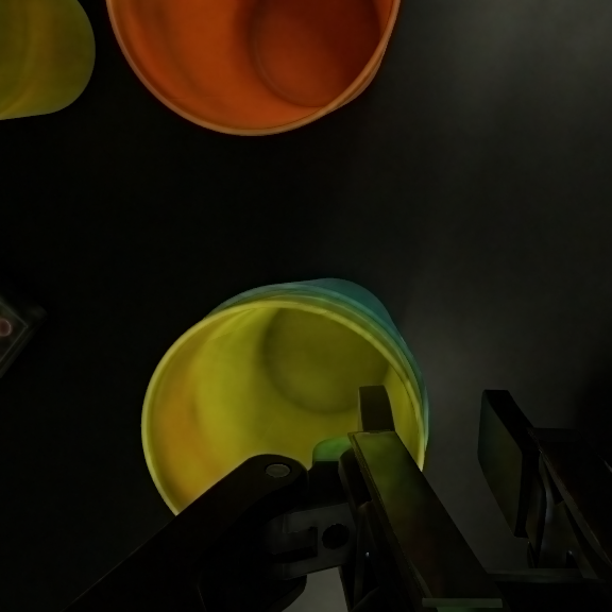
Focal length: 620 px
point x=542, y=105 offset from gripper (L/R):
right: 5.2 cm
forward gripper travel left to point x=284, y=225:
9.9 cm
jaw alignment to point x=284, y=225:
left: 4.8 cm; up: 4.3 cm
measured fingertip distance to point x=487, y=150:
12.1 cm
